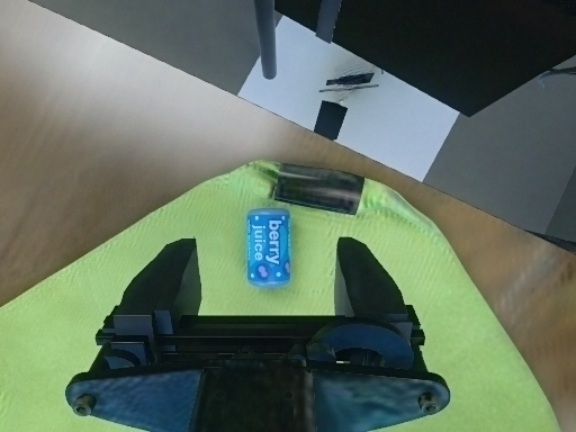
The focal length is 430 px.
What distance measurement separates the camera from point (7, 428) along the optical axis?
21.6 centimetres

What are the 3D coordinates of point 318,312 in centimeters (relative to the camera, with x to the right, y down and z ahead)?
(1.6, 4.9, 22.1)

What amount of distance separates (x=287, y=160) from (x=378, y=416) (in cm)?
14.0

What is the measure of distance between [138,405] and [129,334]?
0.02 metres

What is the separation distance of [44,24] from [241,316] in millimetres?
197

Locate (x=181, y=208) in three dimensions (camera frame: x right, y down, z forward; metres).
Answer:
(-0.055, -0.004, 0.221)

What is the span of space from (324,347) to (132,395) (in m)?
0.05

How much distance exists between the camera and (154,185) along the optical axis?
224mm

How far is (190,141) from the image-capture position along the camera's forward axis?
225 mm

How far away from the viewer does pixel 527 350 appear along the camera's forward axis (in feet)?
0.73

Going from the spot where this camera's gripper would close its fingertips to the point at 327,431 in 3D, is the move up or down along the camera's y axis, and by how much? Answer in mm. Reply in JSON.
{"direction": "down", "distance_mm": 40}

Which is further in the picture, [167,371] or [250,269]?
[250,269]

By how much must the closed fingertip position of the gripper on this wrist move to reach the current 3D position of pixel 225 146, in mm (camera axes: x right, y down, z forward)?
(-25, -55, 54)

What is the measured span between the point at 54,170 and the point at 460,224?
21.4 cm

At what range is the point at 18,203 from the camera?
0.731ft

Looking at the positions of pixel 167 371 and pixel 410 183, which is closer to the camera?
pixel 167 371

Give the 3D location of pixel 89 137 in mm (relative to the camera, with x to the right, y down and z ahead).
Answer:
(-104, -41, 225)

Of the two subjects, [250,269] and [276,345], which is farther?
[250,269]

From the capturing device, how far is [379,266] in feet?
0.47

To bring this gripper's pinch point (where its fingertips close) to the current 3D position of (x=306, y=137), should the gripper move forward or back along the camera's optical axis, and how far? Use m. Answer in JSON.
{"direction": "forward", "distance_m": 0.054}

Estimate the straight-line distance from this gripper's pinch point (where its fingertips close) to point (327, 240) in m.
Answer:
0.06

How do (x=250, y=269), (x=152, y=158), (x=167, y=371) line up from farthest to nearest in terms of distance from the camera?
(x=152, y=158) > (x=250, y=269) > (x=167, y=371)

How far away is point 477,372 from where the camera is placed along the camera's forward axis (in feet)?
0.72

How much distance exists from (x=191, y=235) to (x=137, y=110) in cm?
7.2

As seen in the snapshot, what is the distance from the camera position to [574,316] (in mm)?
224

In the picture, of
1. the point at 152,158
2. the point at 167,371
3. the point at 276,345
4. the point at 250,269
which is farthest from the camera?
the point at 152,158

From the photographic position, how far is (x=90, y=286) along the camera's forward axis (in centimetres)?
22.0
